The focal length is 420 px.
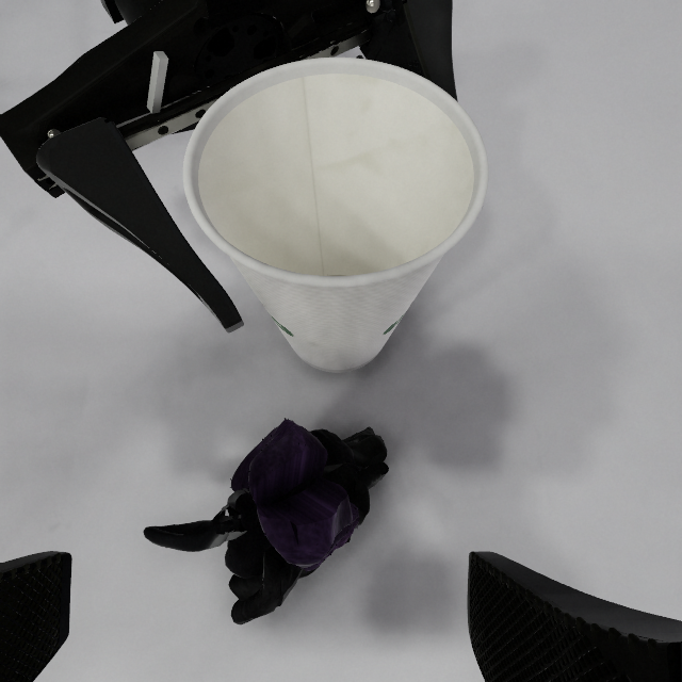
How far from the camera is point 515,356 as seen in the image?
8.72 inches

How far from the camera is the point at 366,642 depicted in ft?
0.567

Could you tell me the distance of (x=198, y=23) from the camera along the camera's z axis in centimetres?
13.1

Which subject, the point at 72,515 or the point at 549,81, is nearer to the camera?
the point at 72,515

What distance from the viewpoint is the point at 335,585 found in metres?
0.181

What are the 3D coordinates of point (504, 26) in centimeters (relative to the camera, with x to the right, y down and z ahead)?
(12.9, -24.8, 32.7)

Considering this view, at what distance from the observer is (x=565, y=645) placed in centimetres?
6.1

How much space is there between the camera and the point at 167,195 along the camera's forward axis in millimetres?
261

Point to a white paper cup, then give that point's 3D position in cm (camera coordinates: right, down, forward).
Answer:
(308, 222), at (-1.5, -5.5, 19.2)

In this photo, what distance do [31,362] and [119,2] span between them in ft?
0.566

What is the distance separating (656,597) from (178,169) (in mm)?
340

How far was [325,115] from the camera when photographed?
0.491ft

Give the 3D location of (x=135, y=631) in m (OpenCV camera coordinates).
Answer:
(-0.086, 0.122, 0.174)

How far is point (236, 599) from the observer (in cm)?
17.8

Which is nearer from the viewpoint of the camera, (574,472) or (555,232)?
(574,472)

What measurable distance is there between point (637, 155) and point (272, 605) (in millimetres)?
336

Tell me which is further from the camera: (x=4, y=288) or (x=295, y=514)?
(x=4, y=288)

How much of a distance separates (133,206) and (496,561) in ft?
0.449
